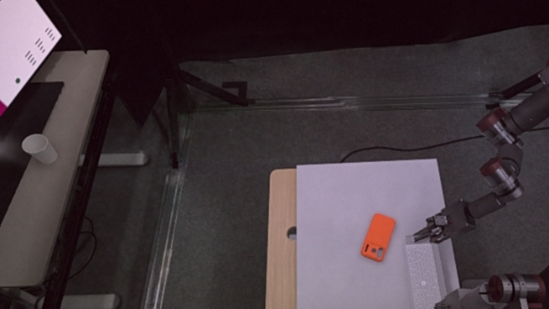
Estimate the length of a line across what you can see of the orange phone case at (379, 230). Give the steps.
Real size ≈ 15.4 cm
Opposite edges: (370, 259), (385, 215)
Size in the image = √((385 − 370)² + (259 − 215)²) = 46 px
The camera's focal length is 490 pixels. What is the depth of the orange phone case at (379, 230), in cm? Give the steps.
Distance from the camera = focal length × real size / size in the image = 490 × 15.4 / 46 = 164.0 cm
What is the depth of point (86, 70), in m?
1.95
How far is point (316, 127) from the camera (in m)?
2.64
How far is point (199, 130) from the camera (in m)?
2.66
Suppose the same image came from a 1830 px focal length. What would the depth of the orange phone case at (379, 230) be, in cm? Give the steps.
Distance from the camera = focal length × real size / size in the image = 1830 × 15.4 / 46 = 612.7 cm
